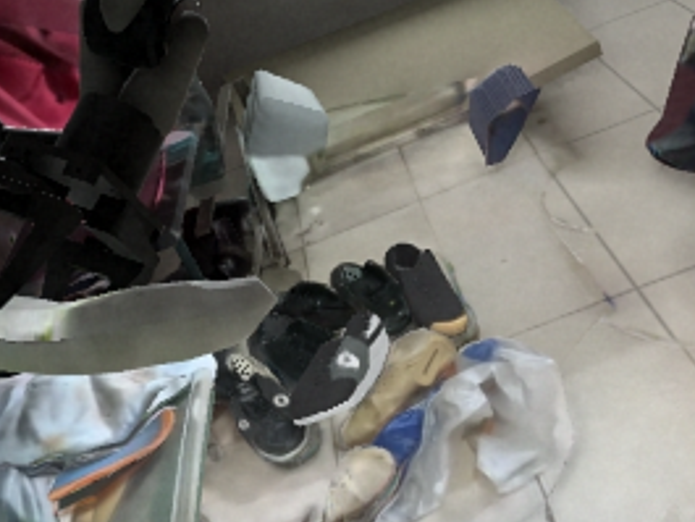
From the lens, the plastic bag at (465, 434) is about 5.1 ft away.
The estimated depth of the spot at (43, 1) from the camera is 4.6 ft.
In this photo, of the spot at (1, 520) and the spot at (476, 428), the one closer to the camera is the spot at (1, 520).
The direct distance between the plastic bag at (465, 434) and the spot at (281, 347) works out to 1.6 ft.
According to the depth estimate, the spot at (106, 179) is 1.7 ft from the camera.
